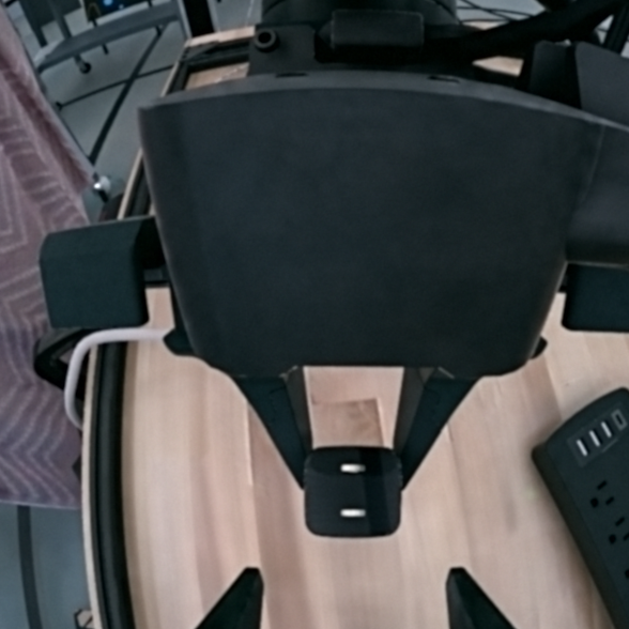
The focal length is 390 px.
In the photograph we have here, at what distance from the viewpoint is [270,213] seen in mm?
33

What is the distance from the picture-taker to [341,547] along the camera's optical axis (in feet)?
0.72

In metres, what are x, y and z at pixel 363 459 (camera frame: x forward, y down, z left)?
(0.118, 0.046, -0.015)

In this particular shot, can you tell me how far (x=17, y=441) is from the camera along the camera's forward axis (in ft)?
2.09

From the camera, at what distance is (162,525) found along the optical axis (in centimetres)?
23.5

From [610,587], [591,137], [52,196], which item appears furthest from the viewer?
[52,196]

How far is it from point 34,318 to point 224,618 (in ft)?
3.12

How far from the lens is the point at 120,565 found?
0.707 ft

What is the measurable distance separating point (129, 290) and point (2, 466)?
816 mm

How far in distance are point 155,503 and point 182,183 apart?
0.28 metres

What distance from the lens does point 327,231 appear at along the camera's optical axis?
0.03 meters

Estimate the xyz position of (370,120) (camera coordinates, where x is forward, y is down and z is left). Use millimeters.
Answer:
(27, -15, -4)

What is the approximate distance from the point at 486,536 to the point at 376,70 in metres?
0.26

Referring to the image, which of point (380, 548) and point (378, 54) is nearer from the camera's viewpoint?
point (378, 54)

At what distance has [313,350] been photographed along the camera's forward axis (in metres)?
0.04

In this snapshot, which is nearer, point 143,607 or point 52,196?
point 143,607

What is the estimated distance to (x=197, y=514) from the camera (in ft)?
0.78
